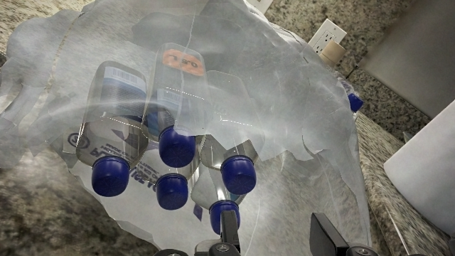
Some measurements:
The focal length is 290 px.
Align with the point at [33, 217]: left or right?
a. right b. left

b.

Should the gripper go up or down in the onboard camera view so it's aimed squarely at the point at [445, 247]?
a. down b. up

a.

Forward gap along the gripper's pointing direction between gripper tips and the point at [158, 195]?
a. 59 mm b. 115 mm

b.

